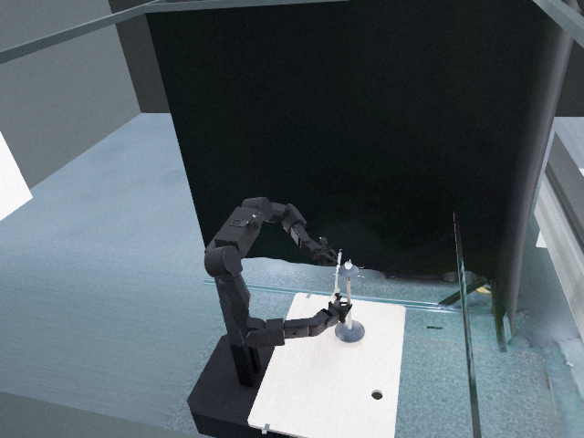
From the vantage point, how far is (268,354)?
2.718 meters

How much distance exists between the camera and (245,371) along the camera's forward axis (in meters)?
2.465

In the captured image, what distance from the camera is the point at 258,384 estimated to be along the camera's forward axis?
254.5cm

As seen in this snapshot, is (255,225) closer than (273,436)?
Yes

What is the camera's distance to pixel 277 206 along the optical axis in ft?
7.590

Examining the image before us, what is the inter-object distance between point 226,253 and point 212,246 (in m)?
0.265

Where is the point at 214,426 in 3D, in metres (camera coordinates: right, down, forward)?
(-0.431, 1.161, 2.446)

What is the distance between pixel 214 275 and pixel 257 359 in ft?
3.239

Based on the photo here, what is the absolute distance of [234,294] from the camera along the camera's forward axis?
182.7cm

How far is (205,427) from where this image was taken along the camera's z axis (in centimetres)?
248.4

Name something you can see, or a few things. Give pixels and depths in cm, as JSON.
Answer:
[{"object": "pole stand", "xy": [355, 333], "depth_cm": 211.5}]

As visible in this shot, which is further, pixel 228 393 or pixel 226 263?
pixel 228 393

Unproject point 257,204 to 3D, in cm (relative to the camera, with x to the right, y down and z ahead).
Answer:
(-16.2, -6.7, 207.1)

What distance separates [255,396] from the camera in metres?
2.483

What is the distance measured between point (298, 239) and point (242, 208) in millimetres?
390

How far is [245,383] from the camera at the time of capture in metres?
2.537

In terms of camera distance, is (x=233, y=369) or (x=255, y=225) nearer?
(x=255, y=225)

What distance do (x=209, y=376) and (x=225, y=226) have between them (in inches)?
45.64
